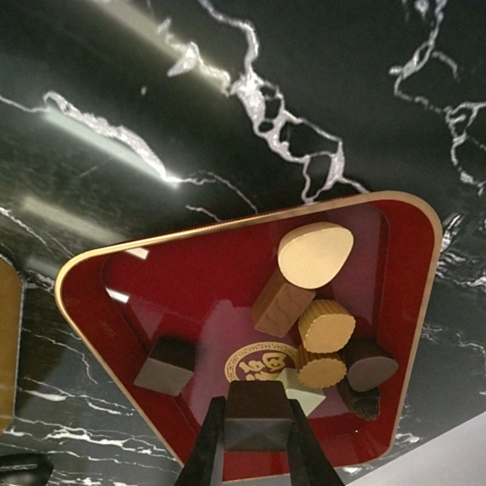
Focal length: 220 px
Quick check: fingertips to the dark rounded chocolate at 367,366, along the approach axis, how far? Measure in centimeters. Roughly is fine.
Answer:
Roughly 3 cm ahead of the tips.
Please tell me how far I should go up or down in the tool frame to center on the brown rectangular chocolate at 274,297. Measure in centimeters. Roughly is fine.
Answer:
Shift 5 cm up.
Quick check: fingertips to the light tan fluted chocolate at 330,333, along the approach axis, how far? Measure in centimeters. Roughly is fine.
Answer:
Roughly 2 cm ahead of the tips.
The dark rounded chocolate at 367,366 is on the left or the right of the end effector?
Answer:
Should be right.
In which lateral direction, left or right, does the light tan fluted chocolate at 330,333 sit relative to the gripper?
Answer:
Pretty sure it's right.
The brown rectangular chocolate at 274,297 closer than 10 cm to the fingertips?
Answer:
yes
